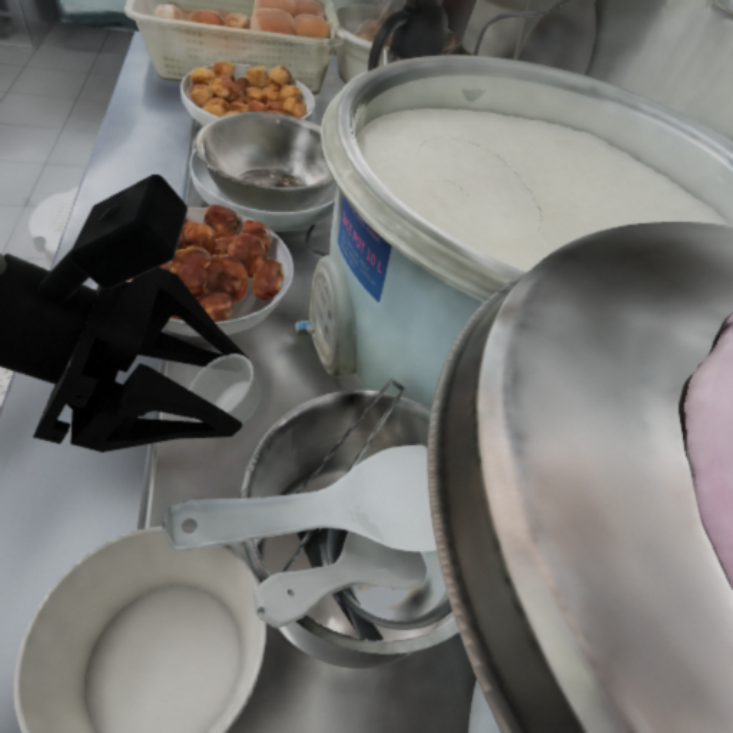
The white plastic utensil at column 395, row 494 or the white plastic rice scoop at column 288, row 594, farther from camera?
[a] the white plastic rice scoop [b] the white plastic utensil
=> [b]
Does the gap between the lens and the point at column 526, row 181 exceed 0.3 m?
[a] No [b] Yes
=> [b]
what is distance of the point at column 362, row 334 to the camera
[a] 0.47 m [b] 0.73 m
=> [a]
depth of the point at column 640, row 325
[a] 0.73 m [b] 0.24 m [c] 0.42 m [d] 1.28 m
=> [b]
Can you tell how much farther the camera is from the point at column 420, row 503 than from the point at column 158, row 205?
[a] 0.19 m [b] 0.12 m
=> [a]
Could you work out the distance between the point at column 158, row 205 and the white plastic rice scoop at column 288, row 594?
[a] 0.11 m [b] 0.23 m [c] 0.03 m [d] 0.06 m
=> [b]
